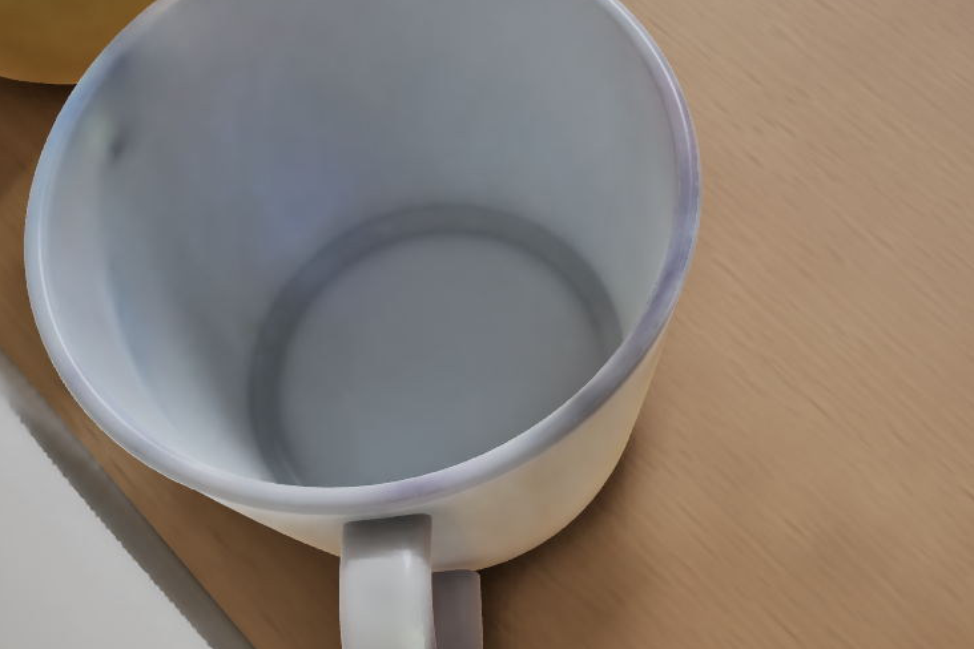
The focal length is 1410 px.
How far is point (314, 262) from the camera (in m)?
0.298
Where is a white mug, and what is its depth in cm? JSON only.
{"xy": [326, 196], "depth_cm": 28.9}
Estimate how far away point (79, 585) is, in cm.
14.1
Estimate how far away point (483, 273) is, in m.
0.298
